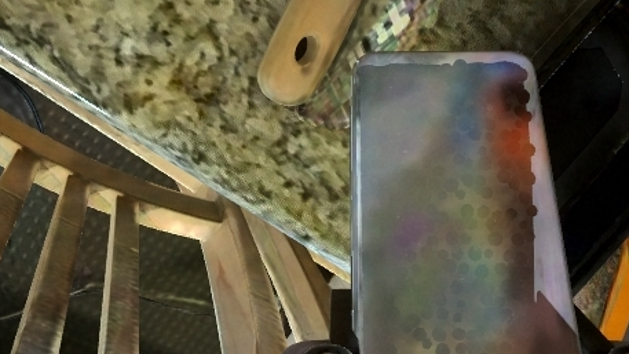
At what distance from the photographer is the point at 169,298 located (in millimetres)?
1369

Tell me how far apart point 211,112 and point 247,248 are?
0.26m

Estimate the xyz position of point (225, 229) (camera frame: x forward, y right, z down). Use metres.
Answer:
(0.556, -0.089, 0.052)

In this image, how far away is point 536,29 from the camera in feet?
1.13

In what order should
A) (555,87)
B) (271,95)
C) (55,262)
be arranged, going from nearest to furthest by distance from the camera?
(271,95)
(555,87)
(55,262)

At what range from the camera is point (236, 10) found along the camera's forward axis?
28.1 centimetres

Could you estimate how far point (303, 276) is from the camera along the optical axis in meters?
0.57

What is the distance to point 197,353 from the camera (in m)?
1.45

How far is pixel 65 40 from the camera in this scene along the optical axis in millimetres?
260

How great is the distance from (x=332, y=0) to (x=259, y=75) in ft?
0.17

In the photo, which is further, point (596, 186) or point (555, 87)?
point (596, 186)

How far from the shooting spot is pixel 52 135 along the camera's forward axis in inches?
45.77

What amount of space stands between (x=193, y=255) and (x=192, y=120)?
110.8 cm

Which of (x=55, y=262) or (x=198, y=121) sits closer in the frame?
(x=198, y=121)

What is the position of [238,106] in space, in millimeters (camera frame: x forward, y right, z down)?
(297, -40, -37)

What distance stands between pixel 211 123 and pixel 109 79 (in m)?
0.05

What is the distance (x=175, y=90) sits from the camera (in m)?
0.28

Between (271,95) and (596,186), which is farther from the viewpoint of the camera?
(596,186)

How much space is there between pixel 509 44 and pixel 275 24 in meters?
0.15

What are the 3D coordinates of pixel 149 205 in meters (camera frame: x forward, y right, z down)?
(0.542, -0.159, 0.028)

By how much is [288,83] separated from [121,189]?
0.31 metres

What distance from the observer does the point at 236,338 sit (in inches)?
16.81

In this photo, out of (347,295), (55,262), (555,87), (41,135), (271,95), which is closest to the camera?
(347,295)
